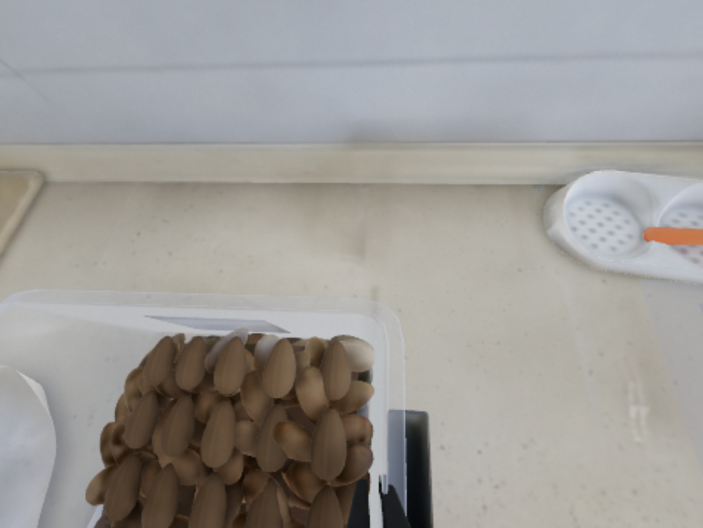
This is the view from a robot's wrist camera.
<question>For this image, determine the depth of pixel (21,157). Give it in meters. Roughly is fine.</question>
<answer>Its depth is about 0.32 m.</answer>
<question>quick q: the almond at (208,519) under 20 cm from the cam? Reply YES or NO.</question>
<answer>YES</answer>
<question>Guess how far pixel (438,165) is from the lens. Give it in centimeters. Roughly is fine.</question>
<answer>It's about 29 cm away.</answer>
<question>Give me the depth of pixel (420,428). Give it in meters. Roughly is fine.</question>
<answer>I'd say 0.10 m.</answer>
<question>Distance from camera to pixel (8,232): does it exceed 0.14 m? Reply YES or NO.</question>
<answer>YES</answer>
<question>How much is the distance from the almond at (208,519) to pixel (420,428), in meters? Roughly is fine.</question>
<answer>I get 0.09 m.</answer>
